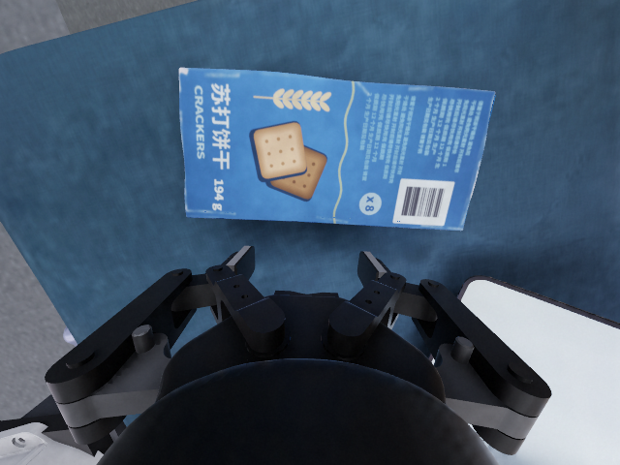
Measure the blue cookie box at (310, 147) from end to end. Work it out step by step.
True span ≈ 21.2 cm
Endpoints: (182, 142), (482, 156)
Span in the image = √((482 − 182)² + (156 − 142)²) = 300 px
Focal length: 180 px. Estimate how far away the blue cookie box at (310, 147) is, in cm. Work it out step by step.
Distance = focal length × true span / span in the image = 180 × 21.2 / 300 = 12.7 cm
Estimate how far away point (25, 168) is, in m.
0.171
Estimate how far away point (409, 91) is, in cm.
12.1
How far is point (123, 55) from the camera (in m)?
0.153
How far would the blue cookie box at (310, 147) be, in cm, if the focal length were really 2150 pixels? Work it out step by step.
Distance = focal length × true span / span in the image = 2150 × 21.2 / 300 = 151.9 cm
